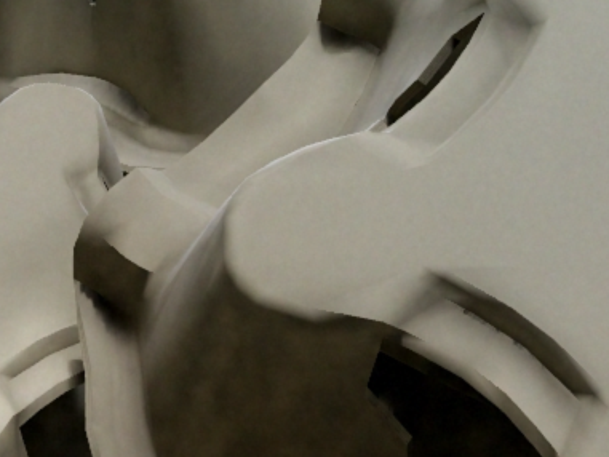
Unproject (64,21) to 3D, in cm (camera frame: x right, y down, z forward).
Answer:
(-4.4, -3.8, 24.1)

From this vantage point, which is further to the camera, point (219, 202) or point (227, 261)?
point (219, 202)

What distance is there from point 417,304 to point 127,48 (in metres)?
0.124

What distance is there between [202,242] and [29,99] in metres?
0.079

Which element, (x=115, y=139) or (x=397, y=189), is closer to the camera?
(x=397, y=189)

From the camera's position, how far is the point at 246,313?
12.6 centimetres

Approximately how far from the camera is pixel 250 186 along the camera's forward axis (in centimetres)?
12.8

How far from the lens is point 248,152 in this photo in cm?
17.6

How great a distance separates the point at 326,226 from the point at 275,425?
25 mm

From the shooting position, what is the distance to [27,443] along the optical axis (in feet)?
0.718

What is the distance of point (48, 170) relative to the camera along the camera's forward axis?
0.198 m

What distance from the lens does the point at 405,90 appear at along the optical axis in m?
0.149

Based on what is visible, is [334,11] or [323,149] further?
[334,11]

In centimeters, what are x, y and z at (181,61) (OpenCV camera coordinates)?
(-2.1, -2.8, 22.1)

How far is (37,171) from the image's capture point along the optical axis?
19.7cm

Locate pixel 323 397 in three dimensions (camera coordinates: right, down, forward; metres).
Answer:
(0.002, 0.017, 0.132)

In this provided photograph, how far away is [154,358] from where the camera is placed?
159 mm

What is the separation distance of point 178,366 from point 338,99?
0.157 feet

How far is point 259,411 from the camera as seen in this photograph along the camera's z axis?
138 millimetres

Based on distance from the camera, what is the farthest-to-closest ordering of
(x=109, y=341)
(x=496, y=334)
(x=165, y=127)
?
1. (x=165, y=127)
2. (x=109, y=341)
3. (x=496, y=334)

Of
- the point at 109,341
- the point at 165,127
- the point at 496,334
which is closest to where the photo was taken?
the point at 496,334

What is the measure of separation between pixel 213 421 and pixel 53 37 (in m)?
0.120

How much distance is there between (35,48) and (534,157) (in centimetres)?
14.2
